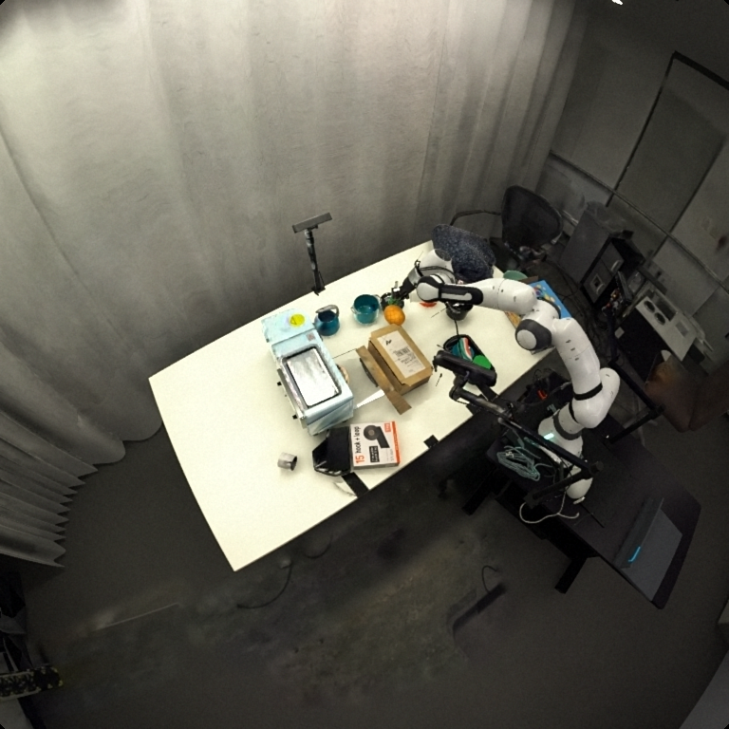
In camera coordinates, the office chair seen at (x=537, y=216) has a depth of 7.0 ft.
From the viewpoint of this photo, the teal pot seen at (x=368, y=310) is 5.3 ft away.
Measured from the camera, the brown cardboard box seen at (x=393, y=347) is 4.5 ft away.
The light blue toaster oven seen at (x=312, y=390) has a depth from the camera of 3.8 ft.
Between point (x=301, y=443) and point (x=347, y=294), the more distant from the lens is point (x=347, y=294).
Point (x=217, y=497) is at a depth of 3.8 ft.
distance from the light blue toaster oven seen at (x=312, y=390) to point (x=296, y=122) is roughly 3.4 ft
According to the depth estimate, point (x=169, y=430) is 4.2 ft from the camera.
